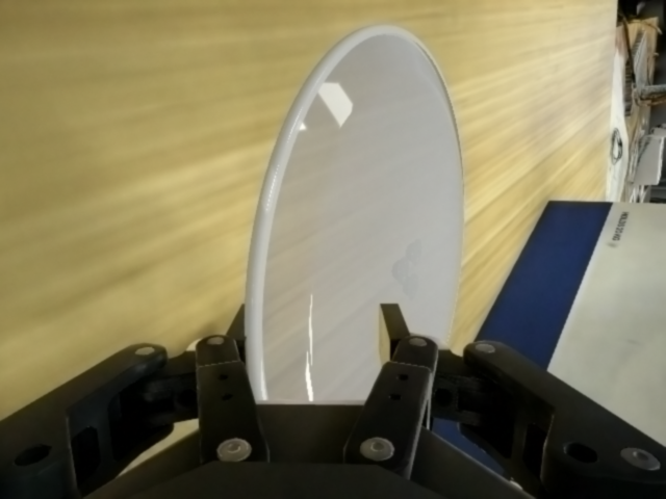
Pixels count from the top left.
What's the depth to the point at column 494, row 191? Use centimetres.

39.7 cm

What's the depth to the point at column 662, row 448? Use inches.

3.3 in

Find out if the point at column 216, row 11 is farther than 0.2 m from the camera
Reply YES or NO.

NO

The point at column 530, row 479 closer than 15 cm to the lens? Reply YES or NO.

YES

